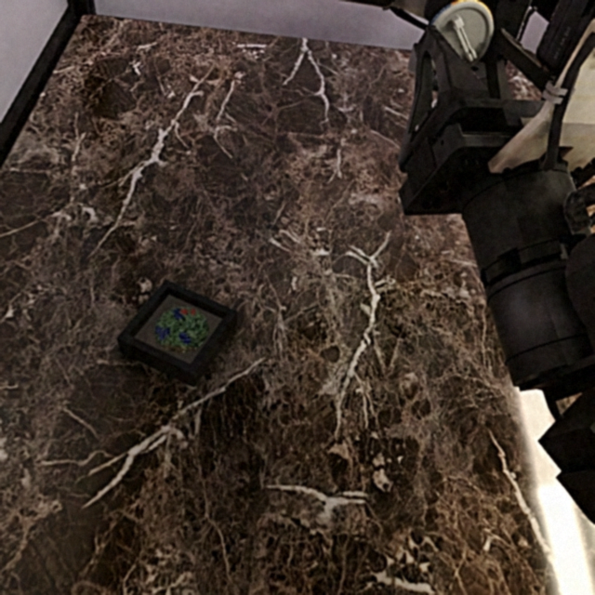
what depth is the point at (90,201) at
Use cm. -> 59.3 centimetres
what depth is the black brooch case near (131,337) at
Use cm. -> 47.5 centimetres
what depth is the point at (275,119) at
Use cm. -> 70.4 centimetres
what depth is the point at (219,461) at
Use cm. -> 44.1 centimetres
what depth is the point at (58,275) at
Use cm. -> 53.3 centimetres
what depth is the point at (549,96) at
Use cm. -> 25.8 centimetres
